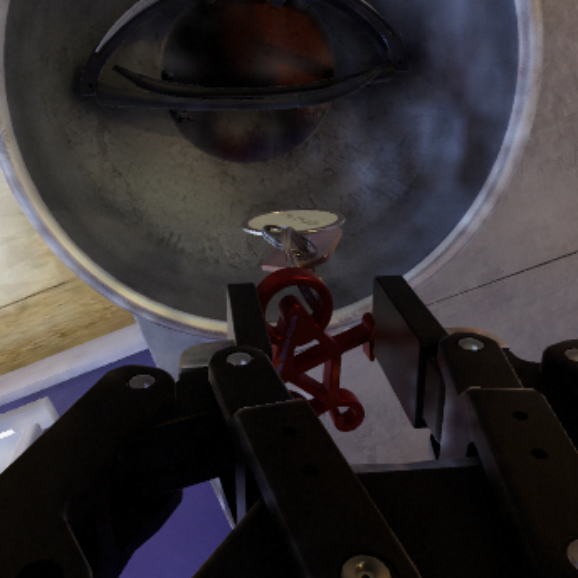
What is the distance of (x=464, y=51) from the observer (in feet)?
0.89

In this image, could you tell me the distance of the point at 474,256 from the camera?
35.1cm

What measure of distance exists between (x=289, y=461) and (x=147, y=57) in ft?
0.79

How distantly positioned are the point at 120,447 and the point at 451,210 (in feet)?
0.65

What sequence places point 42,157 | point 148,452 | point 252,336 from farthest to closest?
point 42,157
point 252,336
point 148,452

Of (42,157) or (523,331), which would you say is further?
(523,331)

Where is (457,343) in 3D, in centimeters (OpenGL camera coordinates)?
(3.3, -1.0, -13.2)

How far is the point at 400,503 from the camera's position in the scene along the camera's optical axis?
3.72 inches

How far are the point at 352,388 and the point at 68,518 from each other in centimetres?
28.8

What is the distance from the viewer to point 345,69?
0.998 feet

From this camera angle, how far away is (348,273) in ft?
0.94

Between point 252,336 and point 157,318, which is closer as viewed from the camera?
point 252,336

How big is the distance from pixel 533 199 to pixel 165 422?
0.28m

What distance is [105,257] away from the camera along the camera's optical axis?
10.12 inches

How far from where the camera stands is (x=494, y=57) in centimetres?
25.7

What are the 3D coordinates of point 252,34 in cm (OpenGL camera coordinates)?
(-1.6, 11.4, -29.4)

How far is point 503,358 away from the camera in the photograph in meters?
0.13
